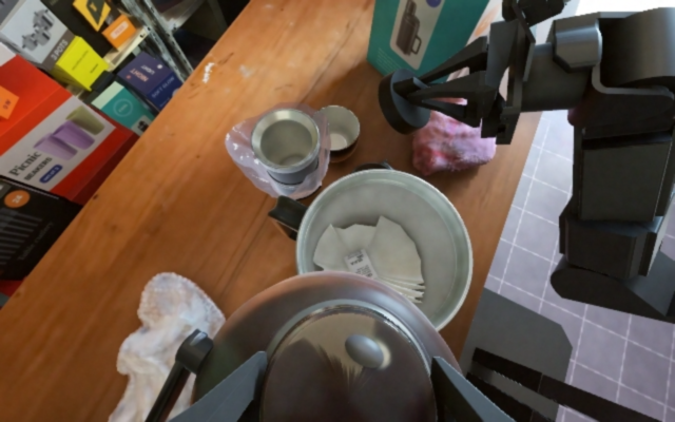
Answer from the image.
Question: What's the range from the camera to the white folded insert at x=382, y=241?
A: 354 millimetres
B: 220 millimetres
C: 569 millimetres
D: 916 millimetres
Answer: A

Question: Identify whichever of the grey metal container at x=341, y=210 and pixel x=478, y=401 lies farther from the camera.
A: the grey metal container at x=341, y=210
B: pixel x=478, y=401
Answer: A

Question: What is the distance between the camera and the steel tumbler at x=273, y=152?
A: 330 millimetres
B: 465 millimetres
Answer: A

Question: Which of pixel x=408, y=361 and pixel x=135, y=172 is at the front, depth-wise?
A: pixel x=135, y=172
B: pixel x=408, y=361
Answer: B

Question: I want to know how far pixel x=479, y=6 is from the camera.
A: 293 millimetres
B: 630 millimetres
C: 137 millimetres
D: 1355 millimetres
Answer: A

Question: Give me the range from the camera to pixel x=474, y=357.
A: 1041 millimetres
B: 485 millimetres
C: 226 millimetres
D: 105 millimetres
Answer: A

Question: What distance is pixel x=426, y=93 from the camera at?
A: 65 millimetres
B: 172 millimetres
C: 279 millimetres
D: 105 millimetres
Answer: C

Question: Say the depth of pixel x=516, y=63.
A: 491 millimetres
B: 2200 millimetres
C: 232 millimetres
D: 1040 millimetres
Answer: C

